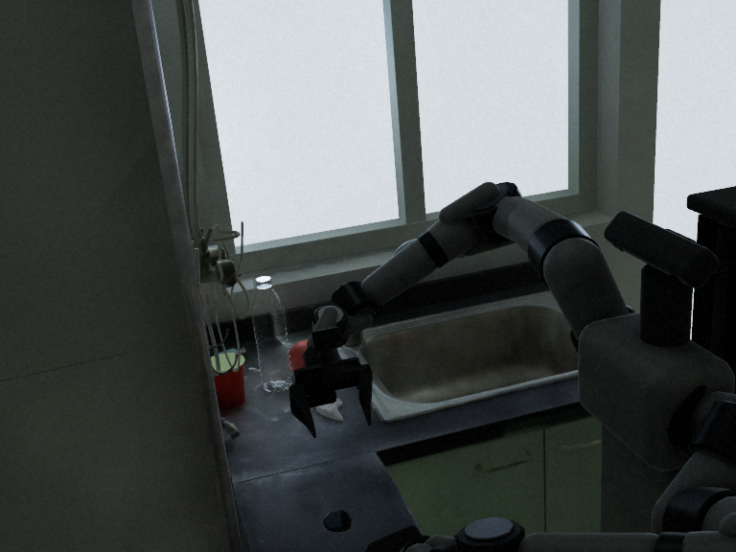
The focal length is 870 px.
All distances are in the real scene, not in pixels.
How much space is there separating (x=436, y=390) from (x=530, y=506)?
1.276 feet

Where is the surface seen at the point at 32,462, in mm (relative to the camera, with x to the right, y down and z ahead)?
(-359, 199, 929)

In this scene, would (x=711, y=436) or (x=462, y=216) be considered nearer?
(x=711, y=436)

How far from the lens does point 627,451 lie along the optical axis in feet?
3.69

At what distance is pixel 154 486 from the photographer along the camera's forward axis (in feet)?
3.22

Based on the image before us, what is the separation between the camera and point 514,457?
5.026 feet

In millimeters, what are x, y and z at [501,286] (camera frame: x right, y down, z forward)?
(309, 23, 2009)

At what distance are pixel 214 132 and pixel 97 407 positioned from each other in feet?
3.20

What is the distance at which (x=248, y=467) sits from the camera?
1.42 meters

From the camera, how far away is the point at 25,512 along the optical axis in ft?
3.10

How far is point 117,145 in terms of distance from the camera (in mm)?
850

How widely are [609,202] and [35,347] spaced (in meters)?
1.52

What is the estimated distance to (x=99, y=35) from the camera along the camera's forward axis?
2.667 ft

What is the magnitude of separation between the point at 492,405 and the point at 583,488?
0.25 metres

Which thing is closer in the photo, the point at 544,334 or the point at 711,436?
the point at 711,436

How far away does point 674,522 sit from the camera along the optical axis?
90.1 cm

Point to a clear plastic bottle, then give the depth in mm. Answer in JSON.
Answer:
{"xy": [270, 359], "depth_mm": 1617}

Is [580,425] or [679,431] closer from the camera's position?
[679,431]
